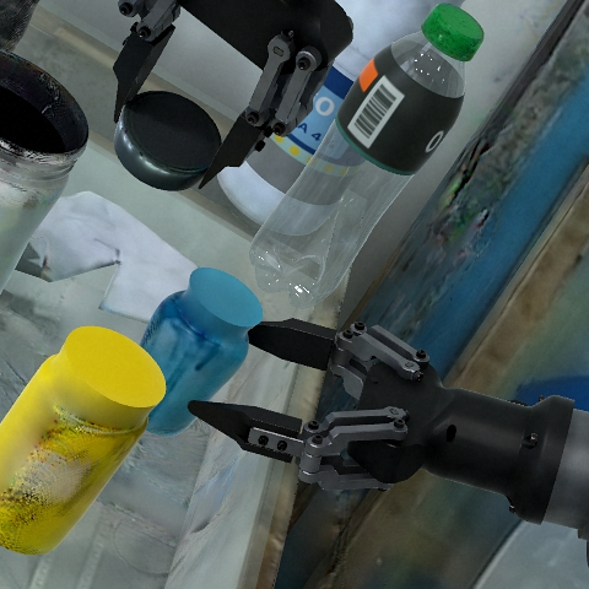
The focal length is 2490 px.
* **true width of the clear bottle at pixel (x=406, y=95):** 5 centimetres
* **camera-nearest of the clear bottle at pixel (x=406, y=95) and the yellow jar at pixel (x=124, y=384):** the yellow jar
